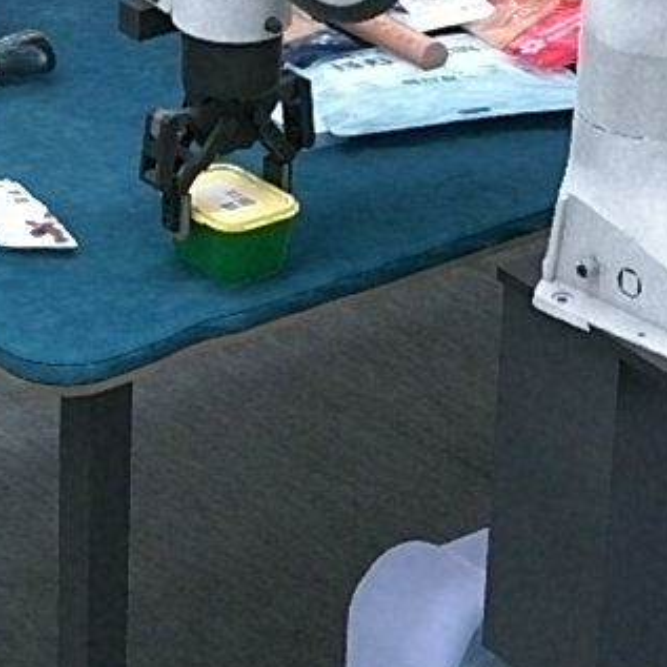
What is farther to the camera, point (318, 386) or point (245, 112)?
point (318, 386)

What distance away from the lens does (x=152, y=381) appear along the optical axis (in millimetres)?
4762

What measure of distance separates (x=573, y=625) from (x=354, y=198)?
372 millimetres

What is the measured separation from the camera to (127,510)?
337.9 centimetres

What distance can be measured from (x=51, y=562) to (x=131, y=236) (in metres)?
1.10

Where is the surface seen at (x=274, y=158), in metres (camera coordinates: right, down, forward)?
(-0.044, -0.131, 3.316)

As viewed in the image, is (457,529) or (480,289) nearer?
(457,529)

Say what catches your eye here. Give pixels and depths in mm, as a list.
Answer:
- yellow lidded container [205,245]: 3287 mm
- white patterned packet [28,230]: 3325 mm
- pale blue bag [440,93]: 3569 mm

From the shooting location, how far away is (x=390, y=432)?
468.1 centimetres

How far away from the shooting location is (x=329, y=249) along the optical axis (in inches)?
132.07

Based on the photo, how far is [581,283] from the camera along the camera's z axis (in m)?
3.27

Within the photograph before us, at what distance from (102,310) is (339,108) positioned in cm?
38.1

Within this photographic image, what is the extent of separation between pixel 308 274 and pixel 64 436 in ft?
0.73

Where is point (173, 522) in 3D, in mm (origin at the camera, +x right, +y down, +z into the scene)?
(-162, 192, 4493)

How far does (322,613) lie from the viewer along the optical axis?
4.35m

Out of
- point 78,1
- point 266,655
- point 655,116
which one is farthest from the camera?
point 266,655

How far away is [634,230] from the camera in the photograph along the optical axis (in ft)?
10.55

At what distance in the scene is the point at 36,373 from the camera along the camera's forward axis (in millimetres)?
3197
